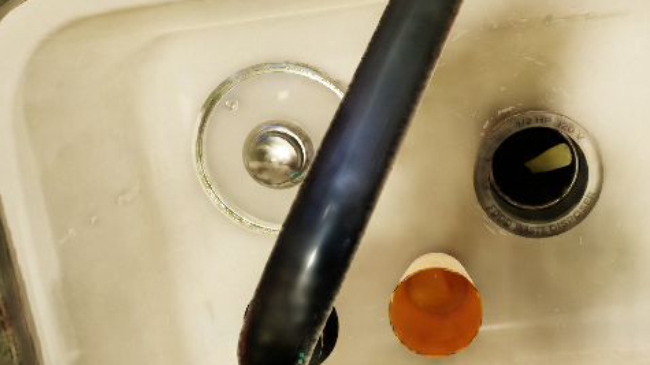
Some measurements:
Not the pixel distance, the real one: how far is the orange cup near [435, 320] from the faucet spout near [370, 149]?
Approximately 51.1 centimetres.
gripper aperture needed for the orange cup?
Approximately 7.9 centimetres.
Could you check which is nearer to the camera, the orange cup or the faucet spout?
The faucet spout.
